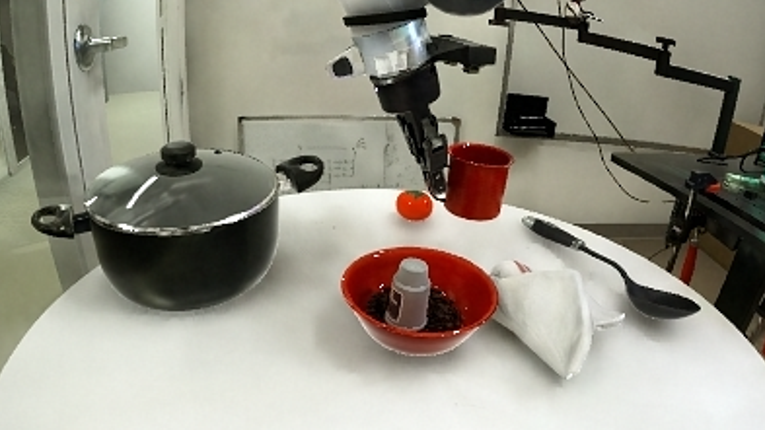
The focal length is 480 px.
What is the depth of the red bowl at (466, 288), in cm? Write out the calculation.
Real span ≈ 15.3 cm
Edges: (346, 301), (497, 301)
Span in the image = 497 − 346 = 151 px
Depth = focal length × real span / span in the image = 480 × 15.3 / 151 = 48.6 cm
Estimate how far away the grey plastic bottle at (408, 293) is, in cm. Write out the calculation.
Real span ≈ 3.8 cm
Edges: (391, 291), (428, 296)
Span in the image = √((428 − 391)² + (296 − 291)²) = 37 px
Depth = focal length × real span / span in the image = 480 × 3.8 / 37 = 49.3 cm
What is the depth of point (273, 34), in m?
1.671
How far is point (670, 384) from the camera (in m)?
0.436
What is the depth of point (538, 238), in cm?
72.5
